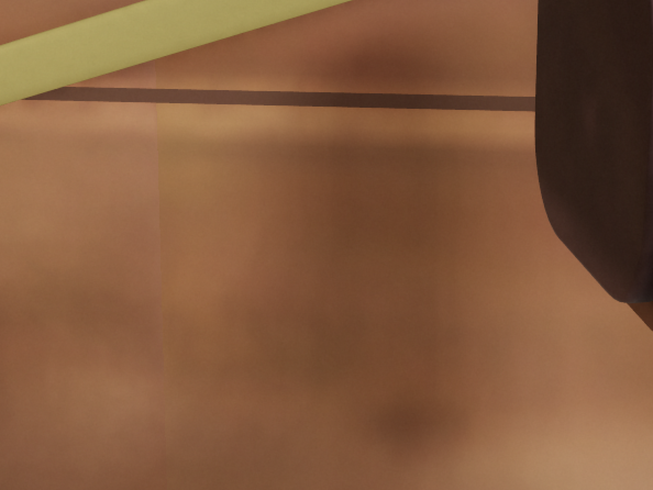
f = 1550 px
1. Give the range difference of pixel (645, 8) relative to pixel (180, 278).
-141 mm.
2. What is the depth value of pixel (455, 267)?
251 mm.
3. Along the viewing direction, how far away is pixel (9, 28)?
245 mm.
